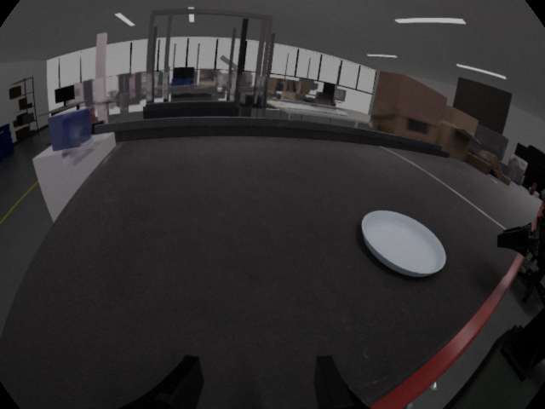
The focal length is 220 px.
In this picture, how far from the camera is pixel x=369, y=132? Answer: 42.1 inches.
what is distance of the carton at x=422, y=98 to the camera Answer: 42.2 inches.
Hey, which is nearer the camera, pixel x=269, y=344 or pixel x=376, y=260? Answer: Pixel x=269, y=344.
